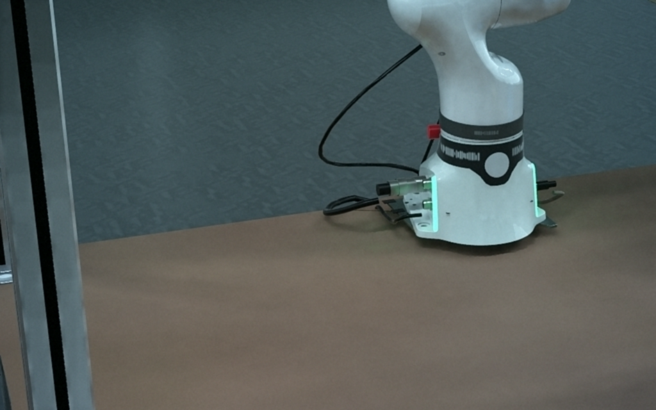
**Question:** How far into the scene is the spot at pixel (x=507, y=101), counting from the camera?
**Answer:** 2.07 m

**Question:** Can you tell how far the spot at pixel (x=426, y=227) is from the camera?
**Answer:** 2.16 m

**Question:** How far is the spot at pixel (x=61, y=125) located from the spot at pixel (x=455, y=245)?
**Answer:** 1.28 m

